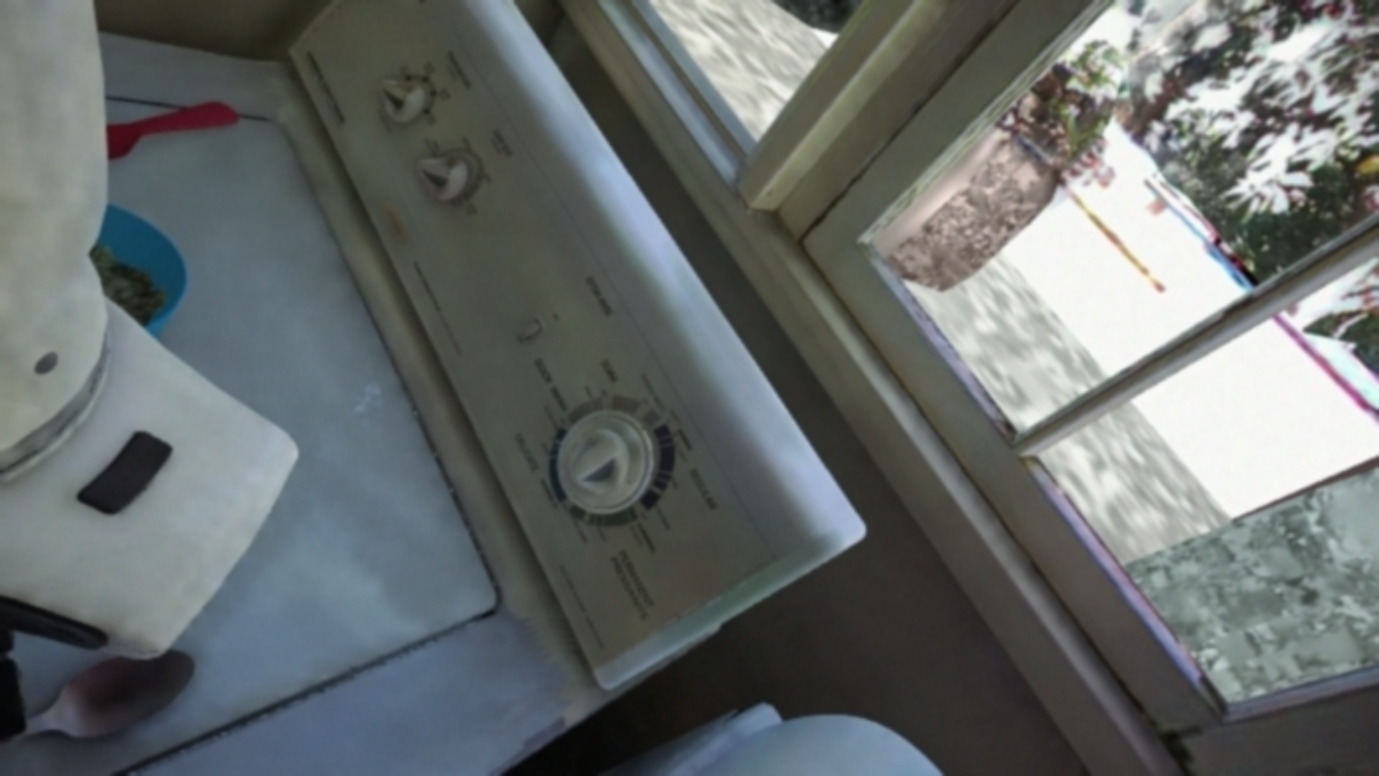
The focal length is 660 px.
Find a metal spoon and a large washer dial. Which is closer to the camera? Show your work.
Metal spoon: pixel (110, 699), depth: about 33.1 cm
Large washer dial: pixel (586, 469), depth: about 46.0 cm
Depths: 33.1 < 46.0
Closer to the camera: metal spoon
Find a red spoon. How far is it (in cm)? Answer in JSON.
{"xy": [207, 112], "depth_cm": 57.5}
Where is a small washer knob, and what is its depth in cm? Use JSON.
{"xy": [440, 178], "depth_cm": 55.2}
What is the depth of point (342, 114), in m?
0.620
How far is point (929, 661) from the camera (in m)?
0.637
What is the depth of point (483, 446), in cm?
51.7
